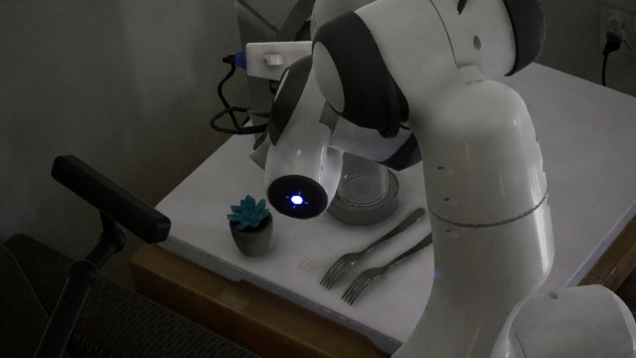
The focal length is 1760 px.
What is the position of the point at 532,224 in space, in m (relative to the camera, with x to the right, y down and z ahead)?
(0.192, 0.040, 1.578)

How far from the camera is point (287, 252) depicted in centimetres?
249.9

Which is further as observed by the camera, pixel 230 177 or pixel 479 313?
pixel 230 177

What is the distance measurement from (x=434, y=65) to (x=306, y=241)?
3.197ft

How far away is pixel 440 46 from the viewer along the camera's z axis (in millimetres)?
1564

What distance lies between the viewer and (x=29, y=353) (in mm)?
2435

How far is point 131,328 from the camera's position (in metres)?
2.483

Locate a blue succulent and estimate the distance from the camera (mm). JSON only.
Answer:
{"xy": [255, 223], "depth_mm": 2448}

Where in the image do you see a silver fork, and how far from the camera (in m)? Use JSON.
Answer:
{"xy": [424, 242], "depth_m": 2.485}

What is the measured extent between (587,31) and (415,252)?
2.952ft

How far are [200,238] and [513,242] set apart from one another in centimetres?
102.3

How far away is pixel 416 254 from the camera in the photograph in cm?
247.2

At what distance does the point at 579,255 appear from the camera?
244.1 centimetres

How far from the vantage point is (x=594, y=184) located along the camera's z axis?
2546 mm

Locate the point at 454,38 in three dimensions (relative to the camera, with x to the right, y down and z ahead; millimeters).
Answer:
(121, -125, 1567)

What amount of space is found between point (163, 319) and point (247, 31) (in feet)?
1.395

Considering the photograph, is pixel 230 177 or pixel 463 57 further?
pixel 230 177

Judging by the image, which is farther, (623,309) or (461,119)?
(623,309)

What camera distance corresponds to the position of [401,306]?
2.398 meters
